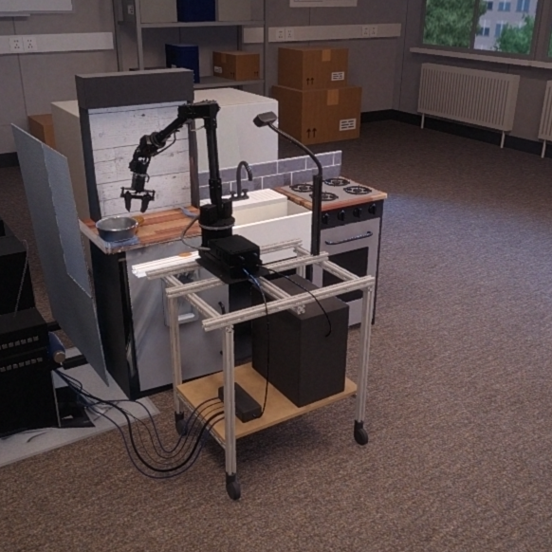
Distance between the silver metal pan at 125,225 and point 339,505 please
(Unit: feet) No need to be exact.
3 ft
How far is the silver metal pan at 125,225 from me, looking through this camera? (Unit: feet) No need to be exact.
6 ft
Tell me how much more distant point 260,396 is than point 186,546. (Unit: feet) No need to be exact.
1 ft
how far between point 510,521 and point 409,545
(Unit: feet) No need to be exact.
1 ft
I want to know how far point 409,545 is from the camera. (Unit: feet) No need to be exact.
5 ft
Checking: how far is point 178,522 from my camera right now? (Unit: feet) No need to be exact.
5 ft
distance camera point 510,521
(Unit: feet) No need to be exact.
5 ft
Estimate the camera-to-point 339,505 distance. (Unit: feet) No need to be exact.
6 ft
